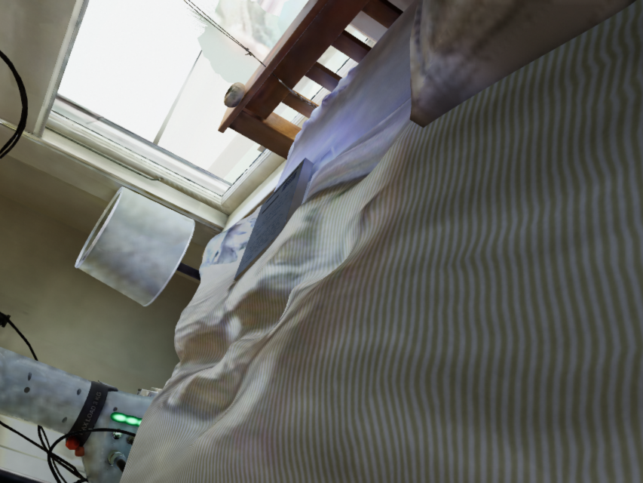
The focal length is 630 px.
Prompt: please estimate depth for the surface at (151, 333)
A rough figure will do.
Response: About 2.2 m.

Prompt: Determine whether the table lamp located at (124, 236) is positioned at a distance of less than 3 m from the camera.
Response: Yes.

Prompt: Given the surface at (96, 284) and the surface at (252, 432), return the one farther from the camera.
Response: The surface at (96, 284).

Prompt: the depth at the surface at (404, 416)? A rough figure will do.
Response: About 0.5 m.

Prompt: Does the surface at (245, 118) lie beyond 0.6 m of the camera?
Response: Yes.

Prompt: Determine the distance from the surface at (404, 416) to the table lamp located at (124, 236). A rough figure will do.
Response: About 1.3 m.

Prompt: Which is nearest the camera out of the surface at (210, 274) and the surface at (242, 422)?
Response: The surface at (242, 422).

